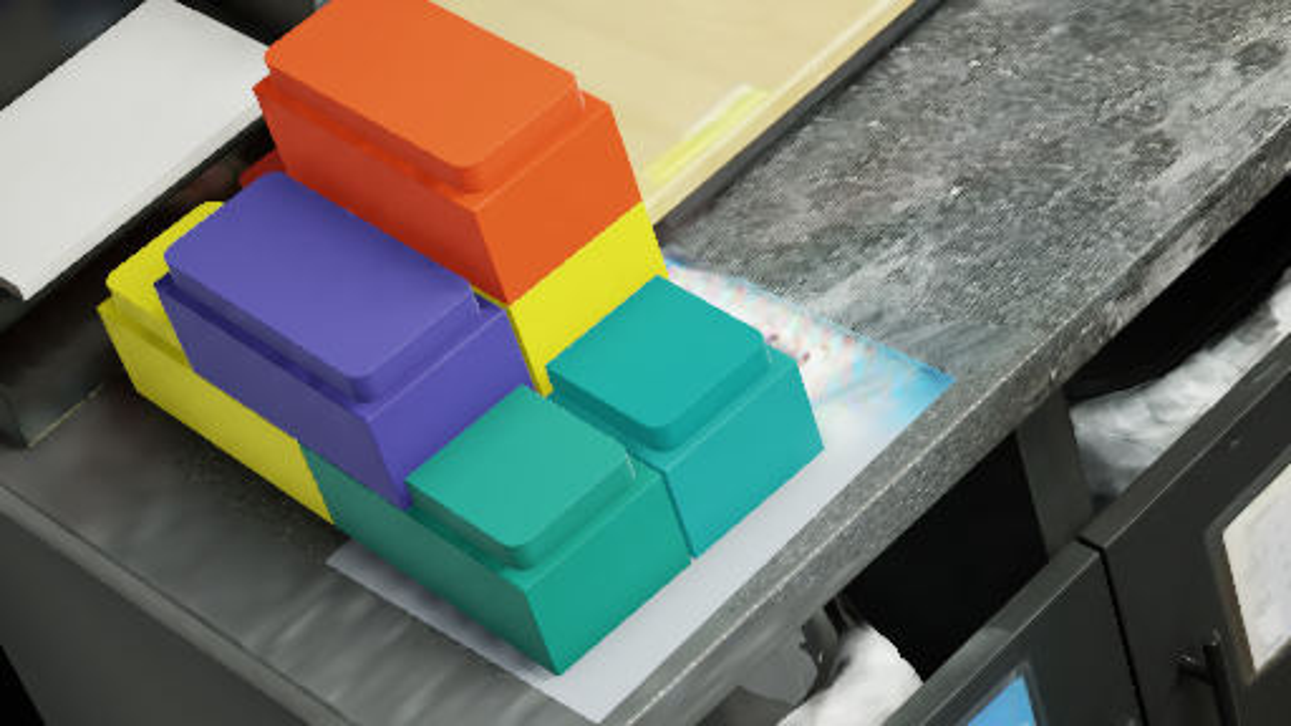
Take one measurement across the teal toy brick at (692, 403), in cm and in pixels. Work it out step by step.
Real span ~ 12.5 cm
Edge pixels: (609, 312), (773, 491)
Apparent span = sqrt((773 - 609)**2 + (491 - 312)**2) = 243 px
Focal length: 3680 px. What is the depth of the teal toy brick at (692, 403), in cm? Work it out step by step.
Depth = focal length * real span / apparent span = 3680 * 12.5 / 243 = 189.3 cm
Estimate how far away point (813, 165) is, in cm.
208.2
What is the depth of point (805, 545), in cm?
186.4
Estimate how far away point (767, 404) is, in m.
1.867
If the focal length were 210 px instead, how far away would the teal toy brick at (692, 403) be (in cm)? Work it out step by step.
Depth = focal length * real span / apparent span = 210 * 12.5 / 243 = 10.8 cm
